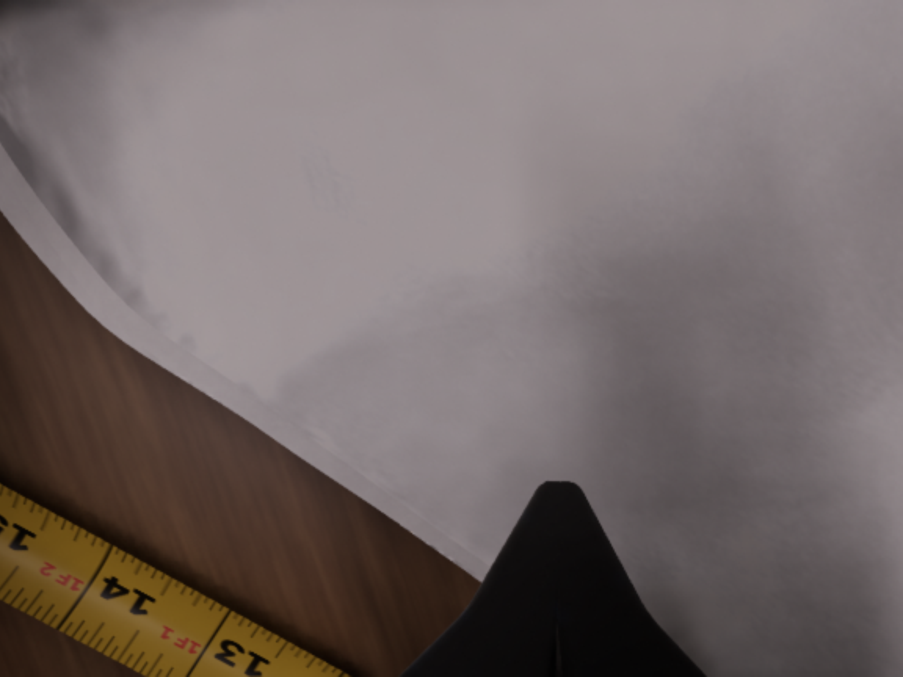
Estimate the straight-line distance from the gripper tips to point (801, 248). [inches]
The gap is 4.1 in.
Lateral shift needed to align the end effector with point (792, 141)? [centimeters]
4.5 cm right or so.
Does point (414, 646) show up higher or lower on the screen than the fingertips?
In the image, point (414, 646) appears lower than the fingertips.
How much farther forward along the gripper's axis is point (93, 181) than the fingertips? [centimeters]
8.0 cm.
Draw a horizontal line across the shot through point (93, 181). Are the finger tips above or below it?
In the shot, the finger tips are below point (93, 181).
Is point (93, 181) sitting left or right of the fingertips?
Confirmed: left.
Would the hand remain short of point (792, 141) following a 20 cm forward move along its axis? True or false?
false
